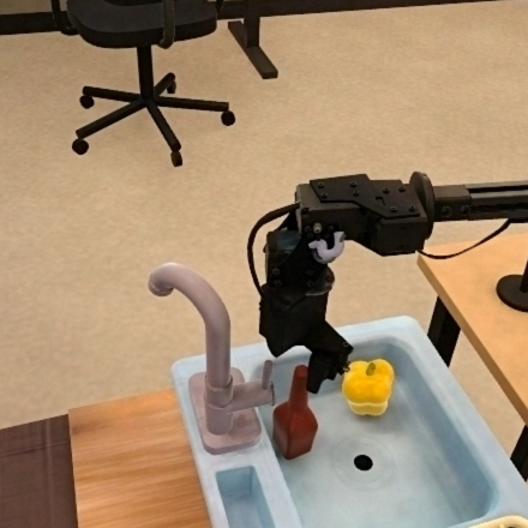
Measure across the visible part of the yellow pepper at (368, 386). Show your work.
Physical size ~ 4.7 cm
Edge pixels: (342, 384), (391, 388)
Apparent size = sqrt((391 - 342)**2 + (388 - 384)**2) = 49 px
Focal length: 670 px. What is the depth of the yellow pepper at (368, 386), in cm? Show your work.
Depth = focal length * physical size / apparent size = 670 * 4.7 / 49 = 64.3 cm
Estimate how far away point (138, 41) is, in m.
2.19
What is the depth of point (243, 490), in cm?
59.8
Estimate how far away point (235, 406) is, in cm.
57.2
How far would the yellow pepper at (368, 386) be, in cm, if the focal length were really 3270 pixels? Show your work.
Depth = focal length * physical size / apparent size = 3270 * 4.7 / 49 = 313.7 cm
